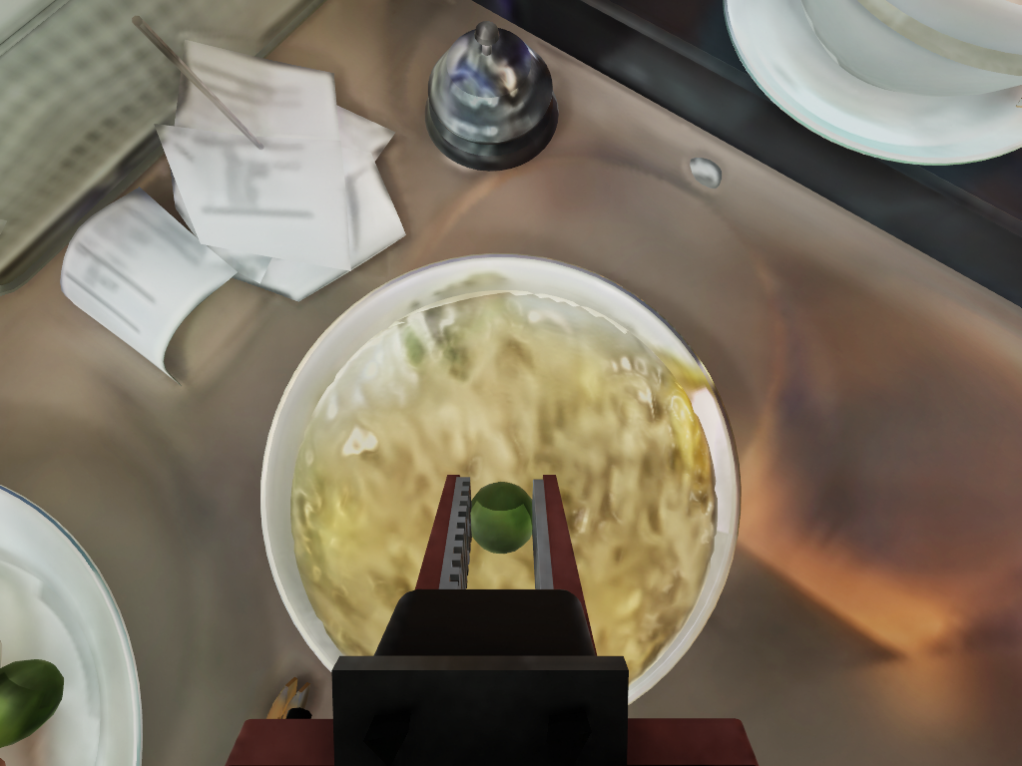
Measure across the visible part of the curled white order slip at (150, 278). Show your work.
True size ≈ 7.0 cm
Edge pixels: (110, 331), (188, 230)
Size in the image = sqrt((188 - 110)^2 + (331 - 230)^2) = 128 px
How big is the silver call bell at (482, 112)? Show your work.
True size ≈ 7.9 cm
Edge pixels: (444, 154), (537, 54)
Size in the image = sqrt((537 - 444)^2 + (154 - 54)^2) = 137 px
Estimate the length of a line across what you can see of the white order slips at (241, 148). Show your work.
True size ≈ 10.6 cm
Edge pixels: (173, 175), (346, 109)
Size in the image = sqrt((346 - 173)^2 + (175 - 109)^2) = 185 px
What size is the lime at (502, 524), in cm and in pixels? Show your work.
True size ≈ 2.1 cm
Edge pixels: (502, 481), (502, 553)
Size in the image = 553 - 481 = 72 px
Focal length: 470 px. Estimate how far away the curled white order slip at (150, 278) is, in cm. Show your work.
Distance from the camera = focal length * true size / size in the image = 470 * 7.0 / 128 = 25.7 cm
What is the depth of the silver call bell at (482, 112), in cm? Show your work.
Distance from the camera = focal length * true size / size in the image = 470 * 7.9 / 137 = 27.1 cm
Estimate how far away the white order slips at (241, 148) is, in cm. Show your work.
Distance from the camera = focal length * true size / size in the image = 470 * 10.6 / 185 = 26.9 cm
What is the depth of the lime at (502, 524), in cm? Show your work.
Distance from the camera = focal length * true size / size in the image = 470 * 2.1 / 72 = 13.7 cm
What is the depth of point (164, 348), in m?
0.249
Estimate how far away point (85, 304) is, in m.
0.261
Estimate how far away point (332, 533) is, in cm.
19.2
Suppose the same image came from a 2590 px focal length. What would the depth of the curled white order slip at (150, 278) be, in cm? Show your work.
Distance from the camera = focal length * true size / size in the image = 2590 * 7.0 / 128 = 141.6 cm
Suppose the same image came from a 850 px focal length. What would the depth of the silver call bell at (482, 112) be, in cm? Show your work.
Distance from the camera = focal length * true size / size in the image = 850 * 7.9 / 137 = 49.0 cm
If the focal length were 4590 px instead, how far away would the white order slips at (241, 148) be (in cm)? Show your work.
Distance from the camera = focal length * true size / size in the image = 4590 * 10.6 / 185 = 263.0 cm
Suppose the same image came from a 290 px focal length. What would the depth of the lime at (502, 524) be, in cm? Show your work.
Distance from the camera = focal length * true size / size in the image = 290 * 2.1 / 72 = 8.5 cm
